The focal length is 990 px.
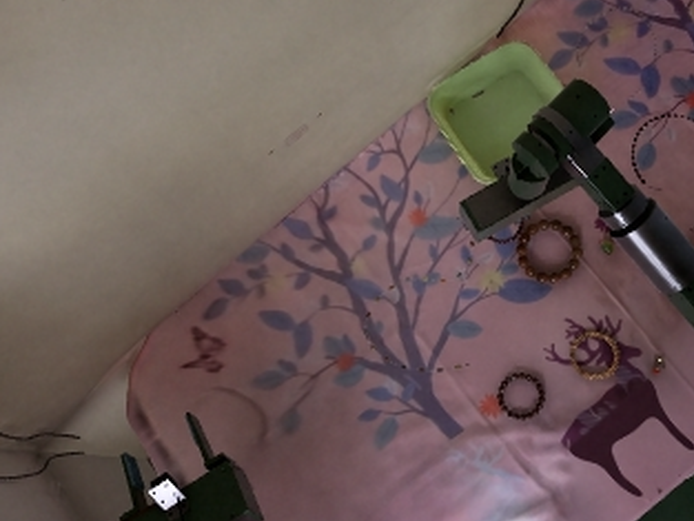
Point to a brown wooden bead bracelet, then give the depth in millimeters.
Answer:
(524,249), 1353 millimeters

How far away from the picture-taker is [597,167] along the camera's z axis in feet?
3.280

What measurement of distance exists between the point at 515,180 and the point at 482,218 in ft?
0.288

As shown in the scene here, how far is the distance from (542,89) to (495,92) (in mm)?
69

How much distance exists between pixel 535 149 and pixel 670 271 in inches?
7.97

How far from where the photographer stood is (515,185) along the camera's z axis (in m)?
1.073

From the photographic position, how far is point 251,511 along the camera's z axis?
1.143 m

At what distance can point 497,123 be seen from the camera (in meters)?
1.414

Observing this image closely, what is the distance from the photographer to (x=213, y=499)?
3.795ft

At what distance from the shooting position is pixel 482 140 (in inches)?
55.59

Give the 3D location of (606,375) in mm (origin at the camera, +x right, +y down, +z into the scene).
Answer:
(345, 153, 1307)

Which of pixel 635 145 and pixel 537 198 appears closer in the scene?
pixel 537 198

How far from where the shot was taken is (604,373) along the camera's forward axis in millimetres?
1311

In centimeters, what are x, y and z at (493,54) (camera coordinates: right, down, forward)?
(20.9, -29.5, 138.8)

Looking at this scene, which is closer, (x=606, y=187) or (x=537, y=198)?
(x=606, y=187)

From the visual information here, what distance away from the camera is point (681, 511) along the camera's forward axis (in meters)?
1.510

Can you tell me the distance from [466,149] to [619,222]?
42.7 cm
